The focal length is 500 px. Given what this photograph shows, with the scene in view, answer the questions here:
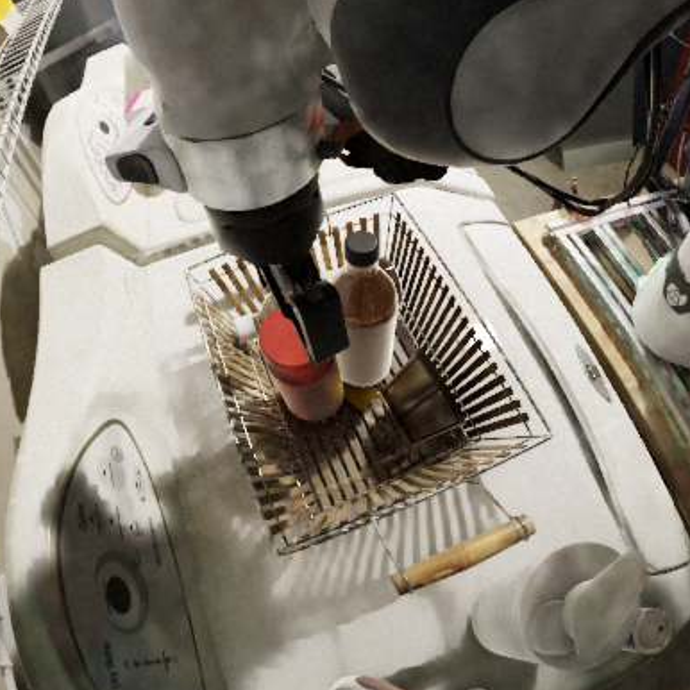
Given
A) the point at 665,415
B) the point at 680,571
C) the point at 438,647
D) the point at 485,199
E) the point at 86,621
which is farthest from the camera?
the point at 485,199

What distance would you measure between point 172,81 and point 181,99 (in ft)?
0.034

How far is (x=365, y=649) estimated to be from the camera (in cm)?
40.9

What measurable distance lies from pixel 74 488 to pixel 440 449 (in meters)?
0.355

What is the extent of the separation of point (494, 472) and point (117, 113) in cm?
83.6

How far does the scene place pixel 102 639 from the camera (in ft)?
1.047

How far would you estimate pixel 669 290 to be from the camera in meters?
0.580

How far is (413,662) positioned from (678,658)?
1254 mm

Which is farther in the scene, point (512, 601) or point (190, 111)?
point (512, 601)

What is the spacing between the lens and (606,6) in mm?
115

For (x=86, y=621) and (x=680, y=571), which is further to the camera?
(x=680, y=571)

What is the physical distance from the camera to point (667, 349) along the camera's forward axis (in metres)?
0.627

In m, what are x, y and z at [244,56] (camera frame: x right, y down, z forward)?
(-0.042, -0.119, 0.181)

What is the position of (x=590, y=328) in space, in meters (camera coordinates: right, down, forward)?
(0.388, -0.029, 0.727)

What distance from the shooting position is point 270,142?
0.222m

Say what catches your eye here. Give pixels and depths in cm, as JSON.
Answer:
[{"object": "red capped jar", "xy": [299, 399], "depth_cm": 47.1}, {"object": "brown wire basket", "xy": [503, 535], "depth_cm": 33.3}, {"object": "white machine", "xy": [488, 244], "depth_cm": 68.1}]

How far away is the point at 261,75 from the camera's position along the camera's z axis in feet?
0.642

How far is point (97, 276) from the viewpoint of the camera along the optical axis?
572 millimetres
